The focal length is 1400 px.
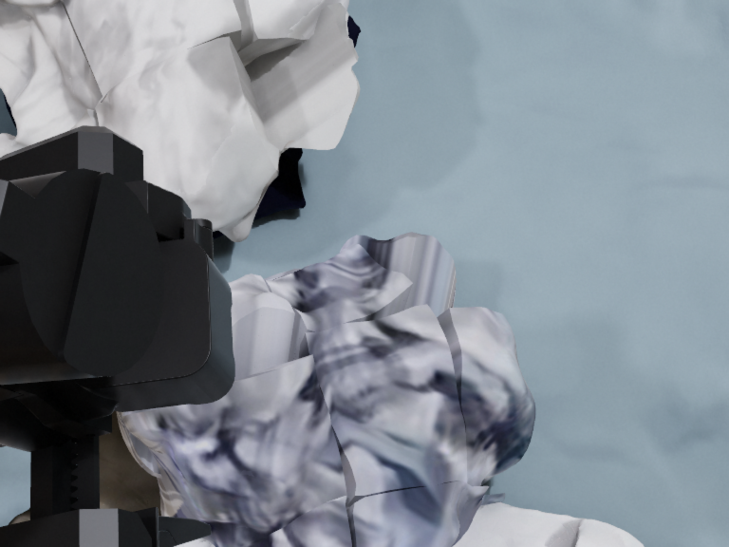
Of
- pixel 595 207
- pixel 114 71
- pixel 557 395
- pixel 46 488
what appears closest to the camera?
pixel 46 488

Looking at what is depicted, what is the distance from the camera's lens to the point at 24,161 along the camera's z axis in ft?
1.744

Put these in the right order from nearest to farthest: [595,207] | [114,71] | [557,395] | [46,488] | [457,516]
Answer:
[46,488] → [457,516] → [114,71] → [557,395] → [595,207]

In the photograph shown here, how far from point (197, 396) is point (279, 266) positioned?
0.489 m

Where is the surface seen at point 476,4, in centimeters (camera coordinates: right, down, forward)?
(8.4, -20.0, 104.4)

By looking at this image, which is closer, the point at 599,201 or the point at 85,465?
the point at 85,465

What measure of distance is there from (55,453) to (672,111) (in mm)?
655

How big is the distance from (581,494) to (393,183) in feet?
0.822

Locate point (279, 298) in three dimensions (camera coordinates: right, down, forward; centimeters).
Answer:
(-4.8, 1.4, 79.3)

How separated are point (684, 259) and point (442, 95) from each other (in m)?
0.209

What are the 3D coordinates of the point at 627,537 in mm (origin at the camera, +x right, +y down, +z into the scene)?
(157, 157, 836)

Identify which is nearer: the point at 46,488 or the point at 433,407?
the point at 46,488

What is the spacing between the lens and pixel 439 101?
40.08 inches

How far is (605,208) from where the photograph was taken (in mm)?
1003

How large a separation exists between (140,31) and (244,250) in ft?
0.598

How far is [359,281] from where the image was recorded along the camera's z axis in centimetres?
84.2

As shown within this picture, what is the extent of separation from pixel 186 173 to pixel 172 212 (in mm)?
357

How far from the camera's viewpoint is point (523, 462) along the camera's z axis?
919 millimetres

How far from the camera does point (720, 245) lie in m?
0.982

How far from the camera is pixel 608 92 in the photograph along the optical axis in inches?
40.58

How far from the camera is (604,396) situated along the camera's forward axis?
0.946 meters

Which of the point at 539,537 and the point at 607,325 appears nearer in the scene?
the point at 539,537

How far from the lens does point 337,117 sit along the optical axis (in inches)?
34.07
